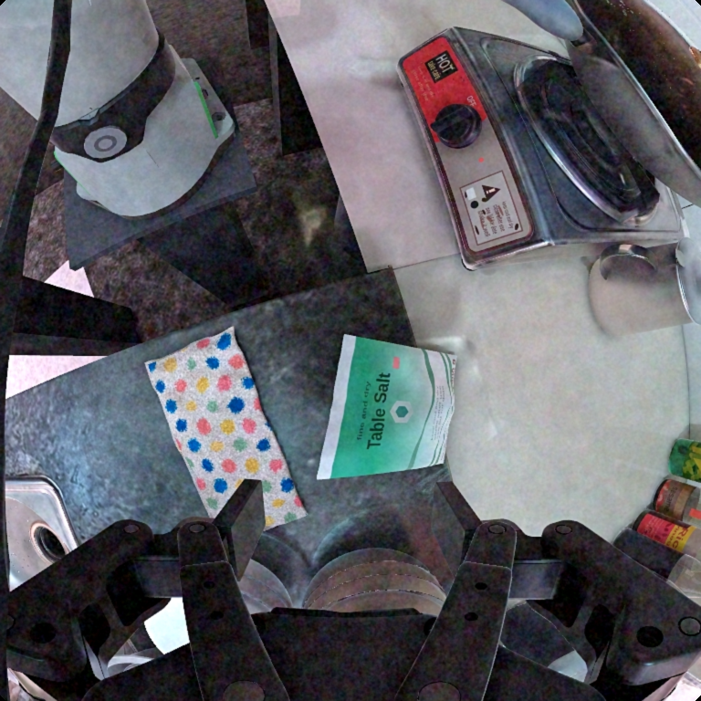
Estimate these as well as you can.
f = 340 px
Prompt: which is deeper the surface at (171, 302) or the surface at (185, 476)
Response: surface at (171, 302)

Prompt: Which one is deeper in the image, the brownish-grey bowl seen at (317, 593) or the surface at (205, 454)?
Response: surface at (205, 454)

Prompt: Which of the polka dot cloth seen at (199, 405) and the surface at (325, 637) is the camera farther from?
Response: polka dot cloth seen at (199, 405)

Prompt: What distance separates the brownish-grey bowl seen at (317, 593) from the polka dot cloth seen at (199, 405)? Measure in millimeters.
Response: 205

Prompt: Along the viewing direction, how far away is the surface at (492, 331)? Measure in millimeters.
Response: 352

Prompt: What's nearer the camera in this picture, the surface at (378, 566) or the surface at (190, 244)?
Response: surface at (378, 566)

